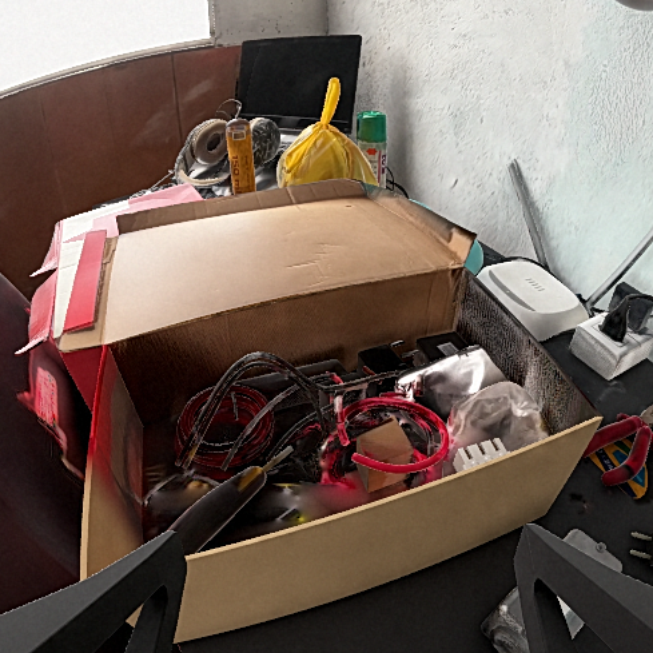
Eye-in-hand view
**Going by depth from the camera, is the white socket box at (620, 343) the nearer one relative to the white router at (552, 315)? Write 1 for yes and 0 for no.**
1

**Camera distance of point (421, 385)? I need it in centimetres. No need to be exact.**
Point (421, 385) sits about 36 cm away.

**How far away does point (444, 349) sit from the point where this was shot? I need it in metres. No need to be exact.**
Roughly 0.42 m from the viewpoint.

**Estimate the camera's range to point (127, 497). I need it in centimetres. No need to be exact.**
Maybe 30 cm.

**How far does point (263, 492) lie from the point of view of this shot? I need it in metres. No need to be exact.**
I'd estimate 0.34 m.

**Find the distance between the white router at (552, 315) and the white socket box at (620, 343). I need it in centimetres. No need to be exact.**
About 10 cm apart.

